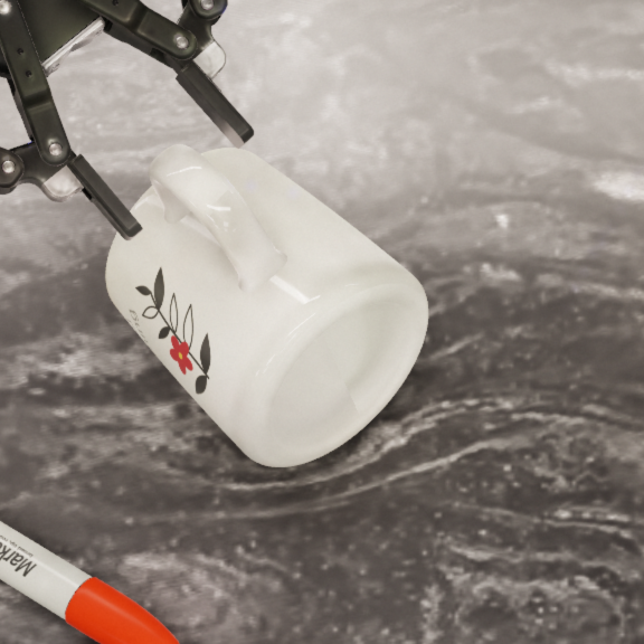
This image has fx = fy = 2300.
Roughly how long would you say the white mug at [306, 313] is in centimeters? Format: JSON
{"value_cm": 13.4}

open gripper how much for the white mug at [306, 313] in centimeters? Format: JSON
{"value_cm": 9.5}

